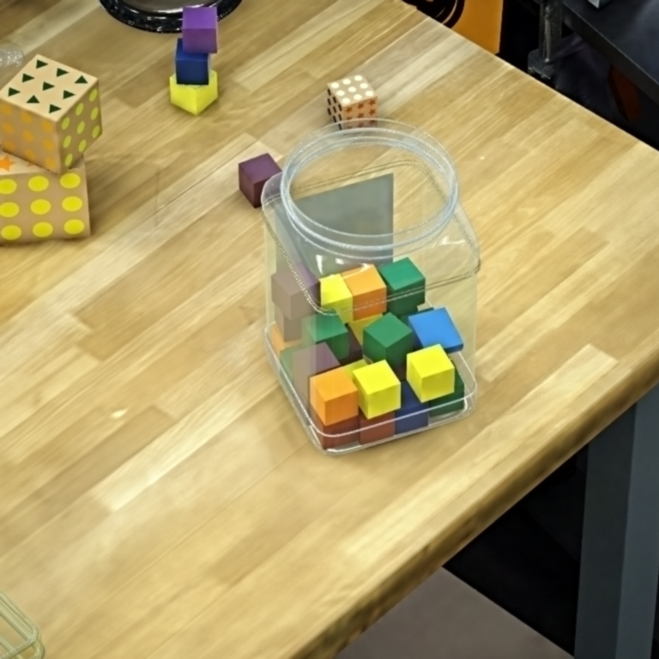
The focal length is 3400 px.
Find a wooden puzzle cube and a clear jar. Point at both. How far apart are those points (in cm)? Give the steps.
Wooden puzzle cube: at (44, 99), depth ~ 241.7 cm
Clear jar: at (378, 202), depth ~ 236.7 cm
Difference in the image plane ~ 25.0 cm
Depth difference = 241.7 - 236.7 = 5.0 cm
Total distance = sqrt(difference in the image plane**2 + depth difference**2) = sqrt(25.0**2 + 5.0**2) = 25.5 cm
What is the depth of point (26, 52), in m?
2.641
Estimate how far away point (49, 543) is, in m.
2.286
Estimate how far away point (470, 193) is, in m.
2.535
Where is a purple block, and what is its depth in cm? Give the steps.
Pixel: (198, 33)
Opposite edges: (199, 6), (199, 54)
Size in the image = 54 - 6 = 48 px
Physical size ~ 3.6 cm
Depth = focal length * physical size / size in the image = 3400 * 3.6 / 48 = 255.0 cm
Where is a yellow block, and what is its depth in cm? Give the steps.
Pixel: (188, 99)
Opposite edges: (170, 94), (216, 91)
Size in the image = sqrt((216 - 170)**2 + (94 - 91)**2) = 46 px
Physical size ~ 3.5 cm
Depth = focal length * physical size / size in the image = 3400 * 3.5 / 46 = 258.7 cm
